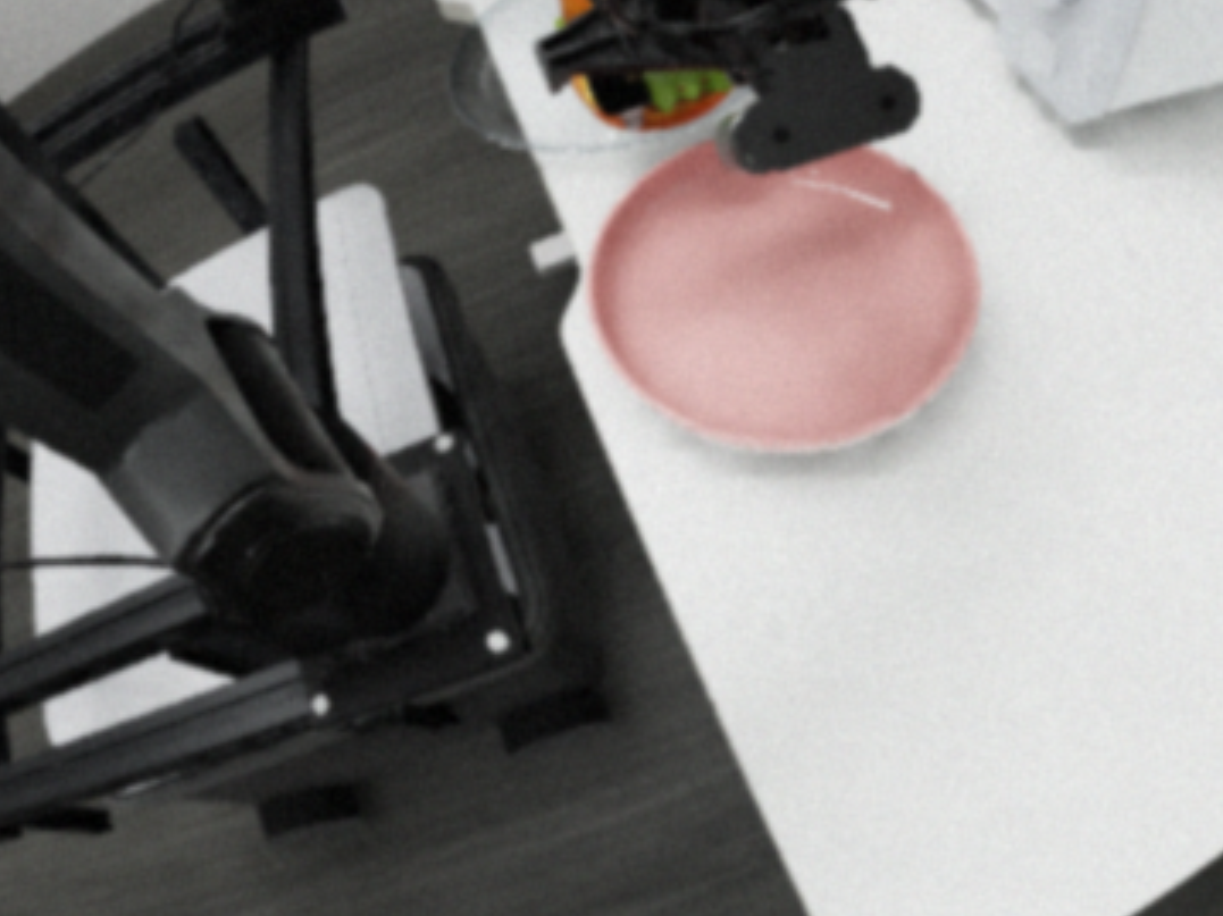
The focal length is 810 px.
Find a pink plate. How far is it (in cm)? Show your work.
Pixel: (788, 284)
Edge pixels: (586, 292), (980, 301)
Span in pixels = sqrt((980 - 586)^2 + (301 - 292)^2) = 394 px
Real span: about 20.7 cm
Depth = focal length * real span / span in pixels = 810 * 20.7 / 394 = 42.6 cm
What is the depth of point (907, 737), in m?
0.34
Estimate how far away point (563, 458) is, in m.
1.24
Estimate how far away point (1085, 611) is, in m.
0.36
